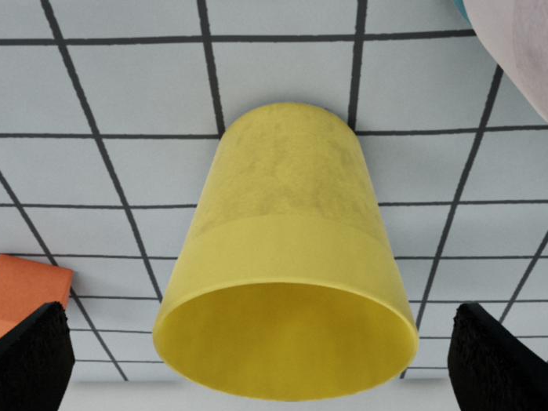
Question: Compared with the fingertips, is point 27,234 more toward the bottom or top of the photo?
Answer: top

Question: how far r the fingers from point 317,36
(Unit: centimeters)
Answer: 9.3 centimeters

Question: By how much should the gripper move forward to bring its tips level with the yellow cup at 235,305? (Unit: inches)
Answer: 1.8 inches

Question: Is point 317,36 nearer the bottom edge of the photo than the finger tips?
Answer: no

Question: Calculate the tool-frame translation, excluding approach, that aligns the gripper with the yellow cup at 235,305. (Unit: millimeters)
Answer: left: 11 millimeters, down: 26 millimeters

